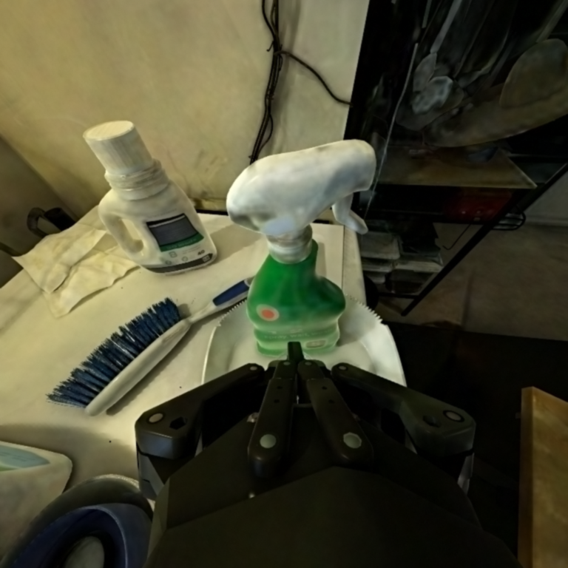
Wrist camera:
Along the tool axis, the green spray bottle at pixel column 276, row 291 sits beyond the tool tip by 0.7 inches.
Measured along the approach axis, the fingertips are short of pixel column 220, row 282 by 9.3 inches.
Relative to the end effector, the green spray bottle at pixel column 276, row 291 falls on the left.
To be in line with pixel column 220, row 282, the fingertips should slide 5.1 inches to the left.
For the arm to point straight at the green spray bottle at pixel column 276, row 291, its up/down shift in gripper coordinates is 1.9 inches up.
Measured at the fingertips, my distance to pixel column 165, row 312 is 10.0 inches.
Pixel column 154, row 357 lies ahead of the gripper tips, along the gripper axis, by 4.9 inches.
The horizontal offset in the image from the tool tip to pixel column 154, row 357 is 7.5 inches to the left.
